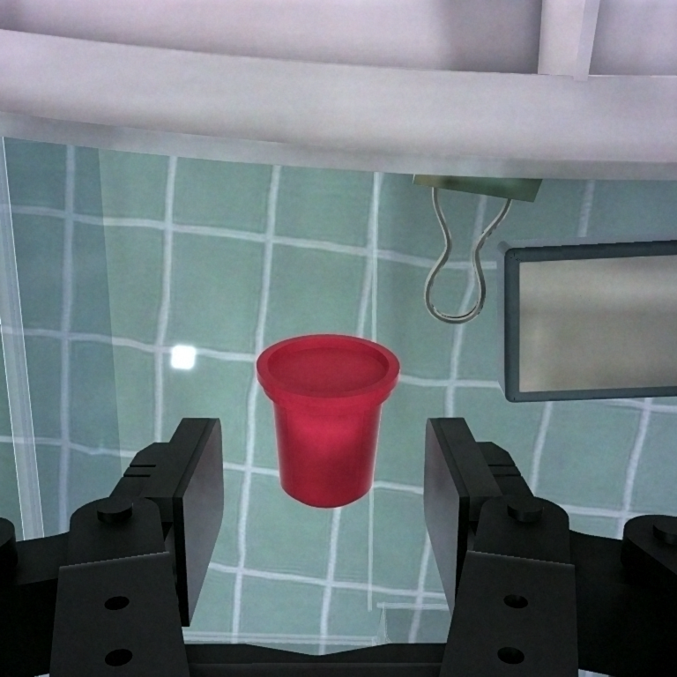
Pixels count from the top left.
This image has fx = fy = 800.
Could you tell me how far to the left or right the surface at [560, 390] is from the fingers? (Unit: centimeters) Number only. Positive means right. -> 4.9
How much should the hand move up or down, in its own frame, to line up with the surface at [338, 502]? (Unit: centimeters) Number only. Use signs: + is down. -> 1.2
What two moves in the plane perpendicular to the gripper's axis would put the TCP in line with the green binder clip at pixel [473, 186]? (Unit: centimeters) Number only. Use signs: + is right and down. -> (3.1, -5.2)
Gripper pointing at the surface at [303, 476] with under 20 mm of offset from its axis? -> Yes.
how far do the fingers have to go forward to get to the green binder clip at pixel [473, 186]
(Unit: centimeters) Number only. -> 2.7
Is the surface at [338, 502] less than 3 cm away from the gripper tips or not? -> Yes.
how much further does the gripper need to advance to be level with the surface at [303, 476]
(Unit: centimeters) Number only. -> 1.2
